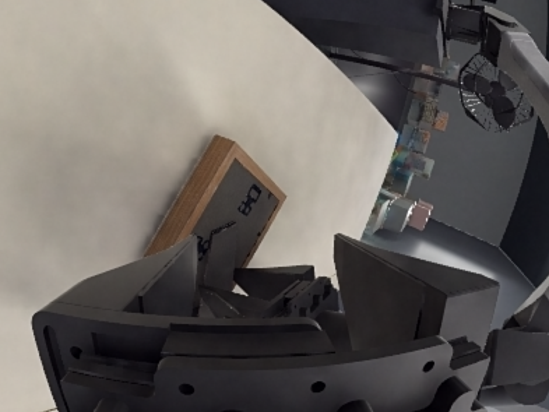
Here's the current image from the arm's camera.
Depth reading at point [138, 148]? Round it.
~19 centimeters

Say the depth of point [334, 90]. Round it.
~39 centimeters

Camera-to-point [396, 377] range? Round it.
~4 centimeters

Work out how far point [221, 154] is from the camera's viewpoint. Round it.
~22 centimeters

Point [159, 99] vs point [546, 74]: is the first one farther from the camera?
No

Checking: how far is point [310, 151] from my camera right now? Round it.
~40 centimeters

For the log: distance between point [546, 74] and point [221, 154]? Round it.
~42 centimeters

